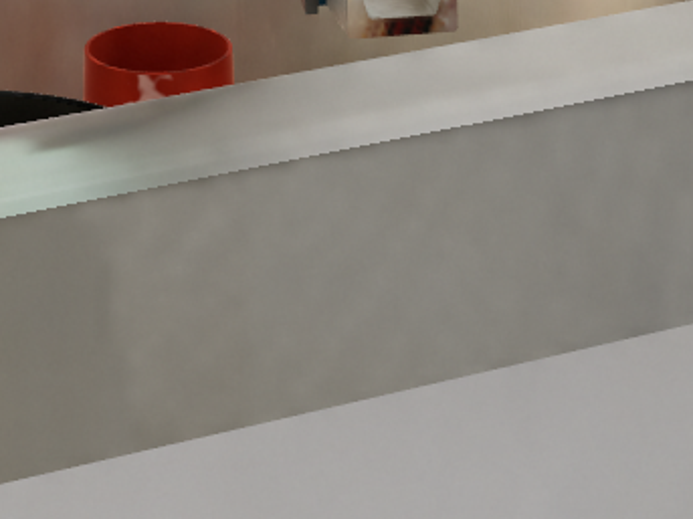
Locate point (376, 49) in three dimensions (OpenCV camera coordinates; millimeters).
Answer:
(10, -70, 1305)

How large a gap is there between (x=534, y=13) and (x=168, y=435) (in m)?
0.579

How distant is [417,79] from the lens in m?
0.789

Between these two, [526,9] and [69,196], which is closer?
[69,196]

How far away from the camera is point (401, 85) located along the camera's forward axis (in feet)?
2.578

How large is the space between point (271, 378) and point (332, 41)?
527 millimetres

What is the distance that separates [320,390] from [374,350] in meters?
0.014

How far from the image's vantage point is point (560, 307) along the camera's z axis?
80.7cm

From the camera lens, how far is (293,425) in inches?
33.85

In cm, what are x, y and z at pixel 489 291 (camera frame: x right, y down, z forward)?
(2.9, 0.7, 79.7)

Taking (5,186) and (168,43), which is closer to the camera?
(5,186)

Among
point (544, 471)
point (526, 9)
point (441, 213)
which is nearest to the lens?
point (441, 213)

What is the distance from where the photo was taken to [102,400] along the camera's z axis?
0.761 meters

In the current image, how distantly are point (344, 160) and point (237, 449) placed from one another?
11.1cm

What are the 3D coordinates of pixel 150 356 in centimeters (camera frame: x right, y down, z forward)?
(-3.8, 1.9, 76.2)

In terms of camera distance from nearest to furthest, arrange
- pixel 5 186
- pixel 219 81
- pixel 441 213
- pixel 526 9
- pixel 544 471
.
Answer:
pixel 5 186 → pixel 441 213 → pixel 544 471 → pixel 219 81 → pixel 526 9

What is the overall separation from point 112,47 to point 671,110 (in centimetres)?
41.4

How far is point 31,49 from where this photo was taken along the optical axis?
1245mm

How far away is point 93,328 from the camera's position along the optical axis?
0.754 m

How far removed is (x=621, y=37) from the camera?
2.665 feet

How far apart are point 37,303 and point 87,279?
11 mm

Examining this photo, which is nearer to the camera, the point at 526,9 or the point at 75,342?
the point at 75,342

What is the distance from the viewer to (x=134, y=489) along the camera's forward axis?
2.791 ft
